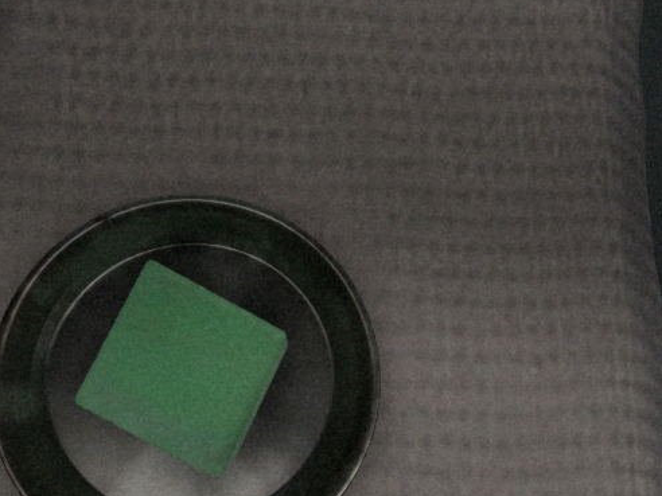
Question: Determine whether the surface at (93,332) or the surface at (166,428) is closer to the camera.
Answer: the surface at (166,428)

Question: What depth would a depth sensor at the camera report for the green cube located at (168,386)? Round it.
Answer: about 26 centimeters

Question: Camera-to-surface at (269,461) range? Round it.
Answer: about 31 centimeters

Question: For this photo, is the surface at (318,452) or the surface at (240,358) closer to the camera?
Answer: the surface at (240,358)

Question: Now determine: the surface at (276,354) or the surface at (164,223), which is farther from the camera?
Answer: the surface at (164,223)

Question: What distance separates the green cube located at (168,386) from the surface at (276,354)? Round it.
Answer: about 4 centimeters

